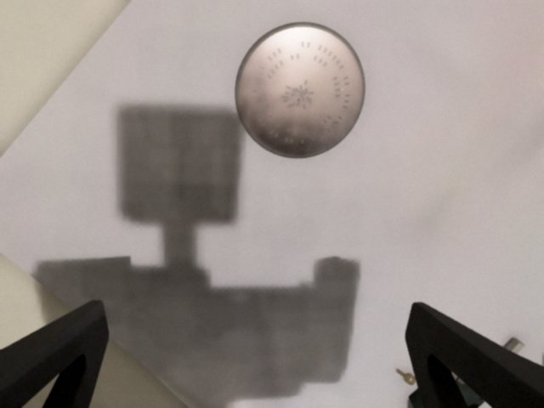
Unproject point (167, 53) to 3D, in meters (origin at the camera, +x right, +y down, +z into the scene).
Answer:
(-0.039, -0.056, 0.141)

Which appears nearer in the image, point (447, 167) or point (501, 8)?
point (501, 8)

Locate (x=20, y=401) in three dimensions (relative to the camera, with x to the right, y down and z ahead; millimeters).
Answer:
(-48, 38, 72)

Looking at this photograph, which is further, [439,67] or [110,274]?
[110,274]

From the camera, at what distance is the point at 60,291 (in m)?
0.176

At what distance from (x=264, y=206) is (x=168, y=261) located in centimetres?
5.1

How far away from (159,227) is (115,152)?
0.037m

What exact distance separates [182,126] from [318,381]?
157mm

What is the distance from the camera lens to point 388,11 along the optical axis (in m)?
0.143

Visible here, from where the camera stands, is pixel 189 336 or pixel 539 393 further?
pixel 189 336

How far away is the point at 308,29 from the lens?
14.1cm

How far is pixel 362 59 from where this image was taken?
0.488ft

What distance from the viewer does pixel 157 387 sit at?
210 mm

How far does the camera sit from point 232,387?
20.9 cm

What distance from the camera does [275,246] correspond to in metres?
0.177

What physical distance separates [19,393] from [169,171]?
100mm

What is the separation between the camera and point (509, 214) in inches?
7.18
